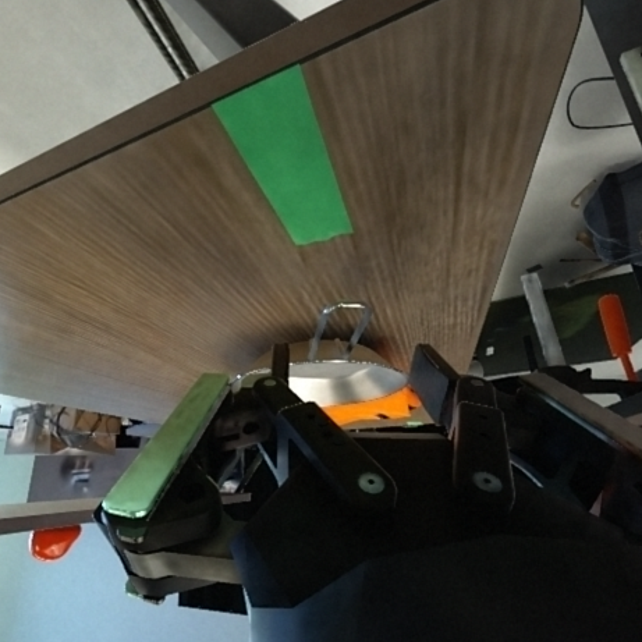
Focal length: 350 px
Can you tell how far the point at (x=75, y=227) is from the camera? 12.7 centimetres
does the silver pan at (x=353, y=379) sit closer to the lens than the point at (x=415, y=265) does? No
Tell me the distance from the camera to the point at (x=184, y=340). 22.5 centimetres
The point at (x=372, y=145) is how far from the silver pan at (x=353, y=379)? 22.3 centimetres
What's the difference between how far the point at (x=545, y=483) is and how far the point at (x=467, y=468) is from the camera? 3.5 centimetres
